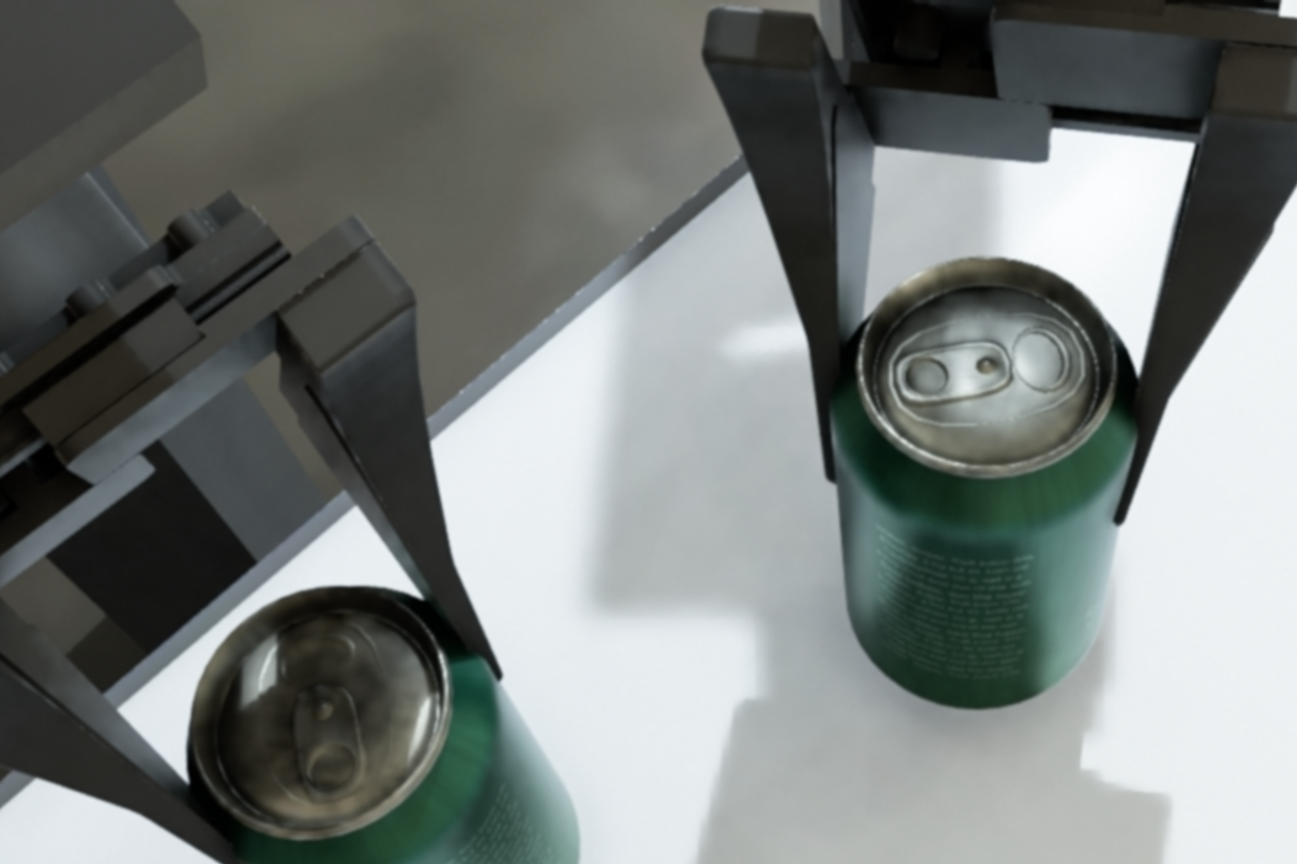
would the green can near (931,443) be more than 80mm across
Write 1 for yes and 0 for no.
0
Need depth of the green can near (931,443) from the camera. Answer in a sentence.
That's 362mm.
